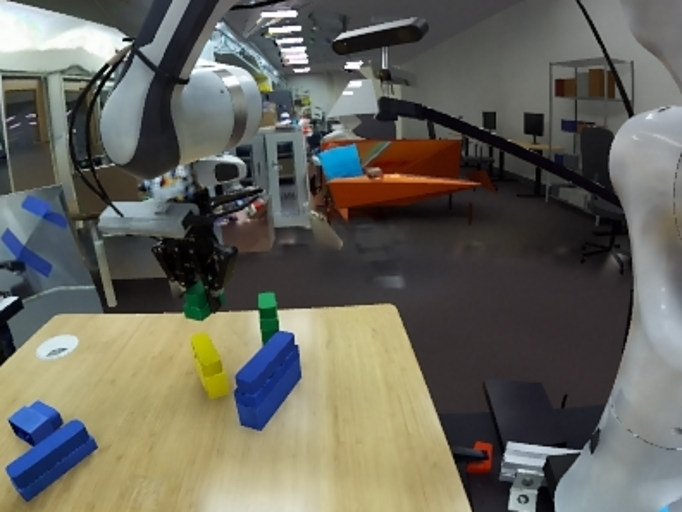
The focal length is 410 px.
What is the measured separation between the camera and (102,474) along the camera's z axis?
15.24 inches

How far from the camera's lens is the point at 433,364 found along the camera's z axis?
1913 mm

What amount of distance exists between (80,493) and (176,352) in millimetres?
323

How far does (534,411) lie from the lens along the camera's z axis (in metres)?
0.572

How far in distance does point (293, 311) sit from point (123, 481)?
472mm

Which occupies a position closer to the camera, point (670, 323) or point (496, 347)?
point (670, 323)

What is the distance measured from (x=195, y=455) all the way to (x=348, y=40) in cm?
63.8

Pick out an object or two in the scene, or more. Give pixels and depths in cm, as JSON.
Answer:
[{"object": "long blue block", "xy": [30, 464], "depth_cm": 33.6}]

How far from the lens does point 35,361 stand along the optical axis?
1.975 ft

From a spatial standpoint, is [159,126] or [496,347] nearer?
[159,126]

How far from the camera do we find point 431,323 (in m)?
2.298

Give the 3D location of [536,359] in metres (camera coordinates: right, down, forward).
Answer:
(0.980, 0.515, 1.873)

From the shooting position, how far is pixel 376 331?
2.344 feet

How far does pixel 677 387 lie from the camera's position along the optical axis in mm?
218

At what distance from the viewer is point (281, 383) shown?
0.529 metres

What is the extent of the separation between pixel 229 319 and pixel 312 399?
0.968 ft

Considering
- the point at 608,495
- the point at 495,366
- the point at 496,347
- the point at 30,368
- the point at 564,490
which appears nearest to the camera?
the point at 608,495

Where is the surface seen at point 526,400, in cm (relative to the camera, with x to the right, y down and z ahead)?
(30.1, 23.3, 59.8)
